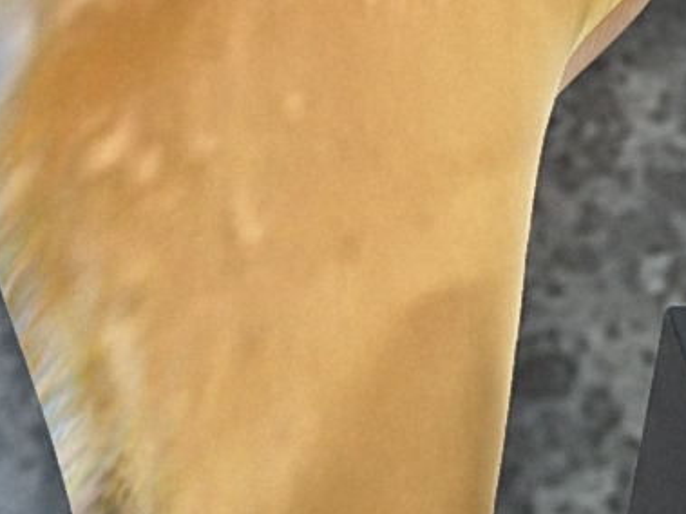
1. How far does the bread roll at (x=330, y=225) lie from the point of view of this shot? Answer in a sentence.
The camera sees the bread roll at (x=330, y=225) at a depth of 14.0 centimetres.
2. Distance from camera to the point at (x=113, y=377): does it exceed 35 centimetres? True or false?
false
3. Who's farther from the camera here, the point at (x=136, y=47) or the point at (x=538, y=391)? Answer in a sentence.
Of the two, the point at (x=136, y=47) and the point at (x=538, y=391), the farther is the point at (x=538, y=391).
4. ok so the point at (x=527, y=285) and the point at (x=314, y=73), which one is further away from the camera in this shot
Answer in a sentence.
Between the point at (x=314, y=73) and the point at (x=527, y=285), the one that lies farther from the camera is the point at (x=527, y=285).
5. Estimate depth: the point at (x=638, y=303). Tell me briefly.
The point at (x=638, y=303) sits 19.3 centimetres from the camera.
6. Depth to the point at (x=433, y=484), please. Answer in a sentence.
From where the picture was taken, the point at (x=433, y=484) is about 14.4 centimetres away.
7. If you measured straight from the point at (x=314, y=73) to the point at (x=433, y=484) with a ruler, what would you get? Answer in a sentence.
The point at (x=433, y=484) lies at a distance from the point at (x=314, y=73) of about 3.7 centimetres.
